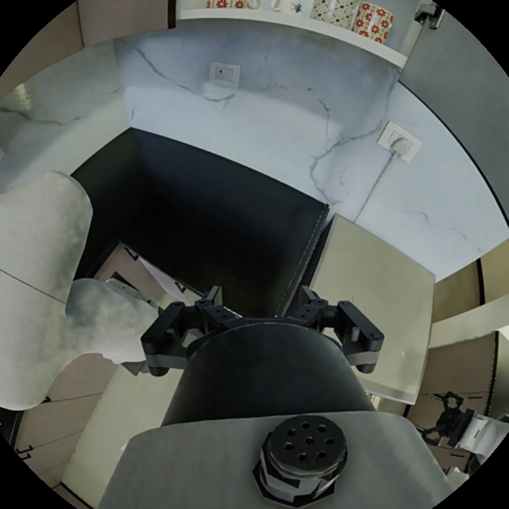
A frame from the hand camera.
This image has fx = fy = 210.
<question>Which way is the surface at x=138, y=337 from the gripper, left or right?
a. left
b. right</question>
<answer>a. left</answer>
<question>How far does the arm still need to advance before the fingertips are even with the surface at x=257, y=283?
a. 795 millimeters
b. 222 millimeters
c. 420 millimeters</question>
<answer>c. 420 millimeters</answer>
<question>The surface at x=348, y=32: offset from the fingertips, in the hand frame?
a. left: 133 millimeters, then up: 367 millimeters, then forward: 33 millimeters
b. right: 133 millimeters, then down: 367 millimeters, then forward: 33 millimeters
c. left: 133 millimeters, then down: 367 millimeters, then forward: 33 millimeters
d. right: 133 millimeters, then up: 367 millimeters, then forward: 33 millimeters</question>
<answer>d. right: 133 millimeters, then up: 367 millimeters, then forward: 33 millimeters</answer>
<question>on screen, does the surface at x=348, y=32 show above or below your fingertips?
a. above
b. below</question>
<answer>a. above</answer>
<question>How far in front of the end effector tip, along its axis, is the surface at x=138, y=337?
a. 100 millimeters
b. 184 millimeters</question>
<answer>a. 100 millimeters</answer>
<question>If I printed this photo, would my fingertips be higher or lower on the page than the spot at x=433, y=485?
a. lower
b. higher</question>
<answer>b. higher</answer>
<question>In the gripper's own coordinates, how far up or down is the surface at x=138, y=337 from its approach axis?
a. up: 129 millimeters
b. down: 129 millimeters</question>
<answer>b. down: 129 millimeters</answer>
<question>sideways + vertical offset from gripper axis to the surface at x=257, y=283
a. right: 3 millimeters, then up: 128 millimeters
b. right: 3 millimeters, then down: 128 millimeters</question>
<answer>b. right: 3 millimeters, then down: 128 millimeters</answer>
